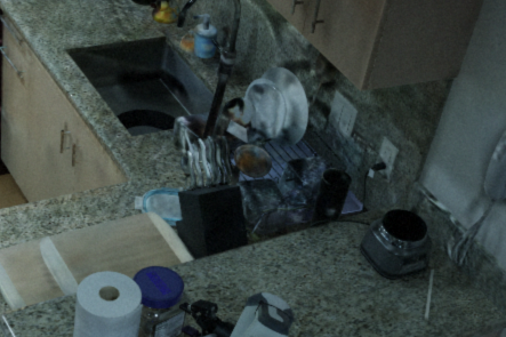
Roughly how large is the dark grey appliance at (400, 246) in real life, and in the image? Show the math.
True size ≈ 19.1 cm
Endpoints: (374, 220), (424, 270)
Apparent size = √((424 − 374)² + (270 − 220)²) = 71 px
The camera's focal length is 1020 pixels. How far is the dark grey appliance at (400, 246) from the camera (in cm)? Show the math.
Distance from the camera = focal length × true size ÷ apparent size = 1020 × 19.1 ÷ 71 = 274.4 cm
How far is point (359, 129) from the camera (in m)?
3.05
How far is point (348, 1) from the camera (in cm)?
245.2
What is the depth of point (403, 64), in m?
2.52
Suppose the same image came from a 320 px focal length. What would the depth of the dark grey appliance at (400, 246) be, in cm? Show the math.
Distance from the camera = focal length × true size ÷ apparent size = 320 × 19.1 ÷ 71 = 86.1 cm
